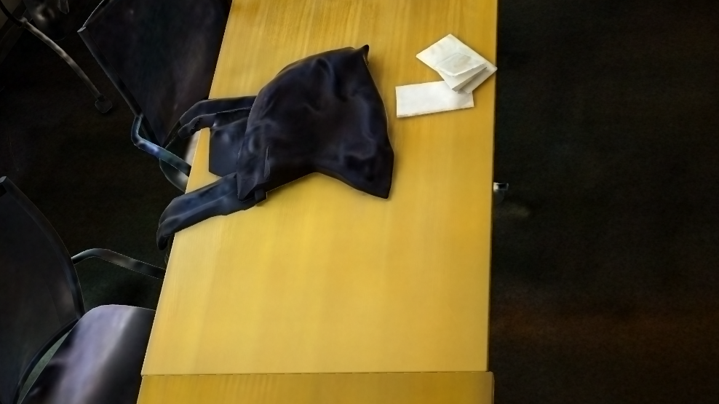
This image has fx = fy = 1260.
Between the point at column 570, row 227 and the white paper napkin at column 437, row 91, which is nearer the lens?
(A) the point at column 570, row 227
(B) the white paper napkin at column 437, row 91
(B)
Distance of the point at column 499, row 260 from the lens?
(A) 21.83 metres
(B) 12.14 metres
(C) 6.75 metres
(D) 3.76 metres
(D)
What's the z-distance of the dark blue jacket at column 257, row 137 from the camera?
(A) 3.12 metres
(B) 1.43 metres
(A)
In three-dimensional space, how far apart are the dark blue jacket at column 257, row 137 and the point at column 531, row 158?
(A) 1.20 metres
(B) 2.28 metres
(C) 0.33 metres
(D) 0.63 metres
(A)
